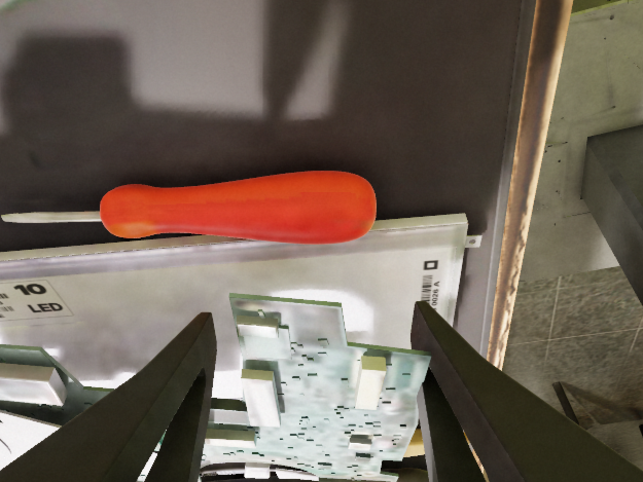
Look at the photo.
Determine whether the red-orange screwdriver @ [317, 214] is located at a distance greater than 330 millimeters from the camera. No.
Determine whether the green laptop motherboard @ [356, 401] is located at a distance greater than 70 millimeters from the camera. Yes.
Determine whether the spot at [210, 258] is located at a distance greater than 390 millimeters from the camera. No.
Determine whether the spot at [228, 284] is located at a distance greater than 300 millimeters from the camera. No.
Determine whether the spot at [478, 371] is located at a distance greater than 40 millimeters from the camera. Yes.
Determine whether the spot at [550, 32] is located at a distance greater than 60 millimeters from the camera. Yes.
